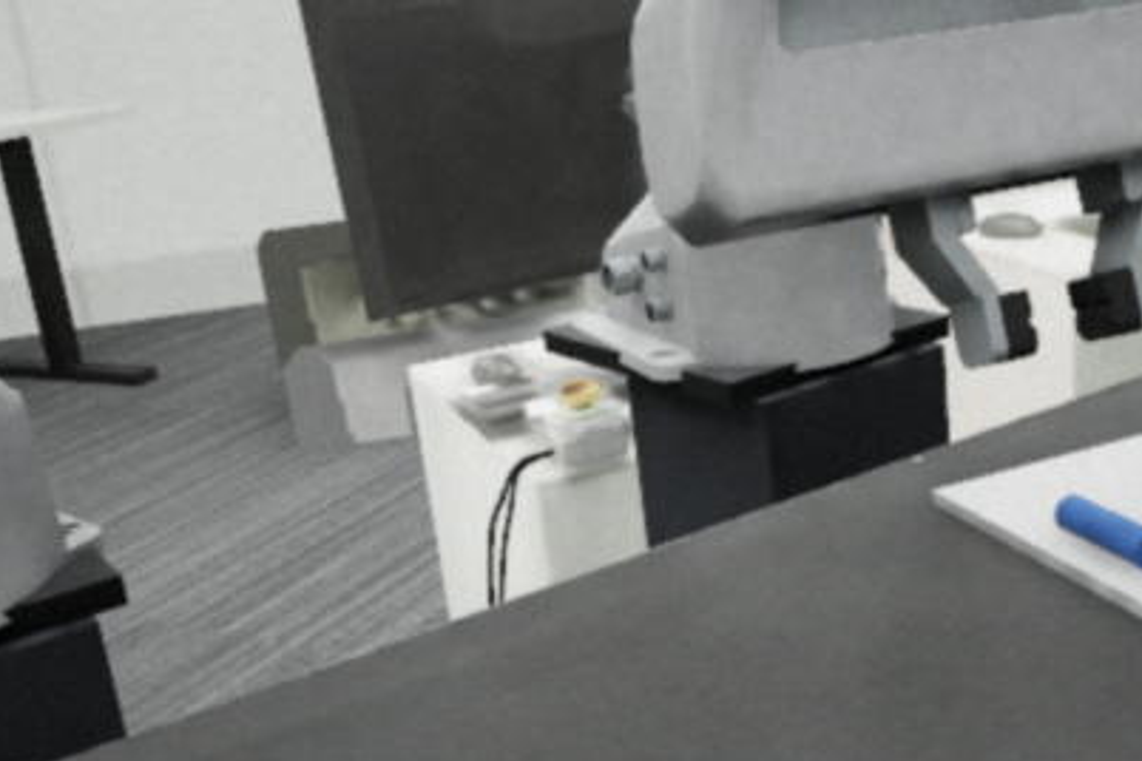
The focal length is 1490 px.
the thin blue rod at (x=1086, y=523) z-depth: 57.2 centimeters
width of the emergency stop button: 7.8 centimeters
